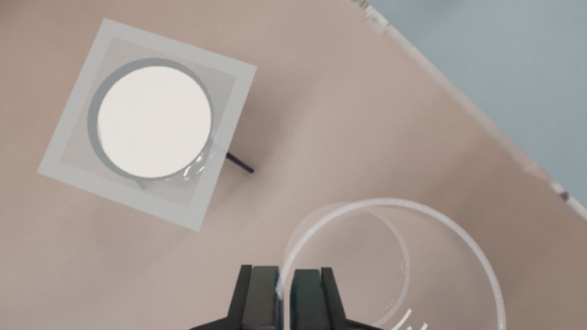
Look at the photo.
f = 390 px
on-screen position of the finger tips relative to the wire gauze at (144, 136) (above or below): Below.
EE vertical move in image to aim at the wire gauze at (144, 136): Up.
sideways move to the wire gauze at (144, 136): Left by 104 mm.
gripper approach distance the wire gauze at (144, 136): 129 mm.
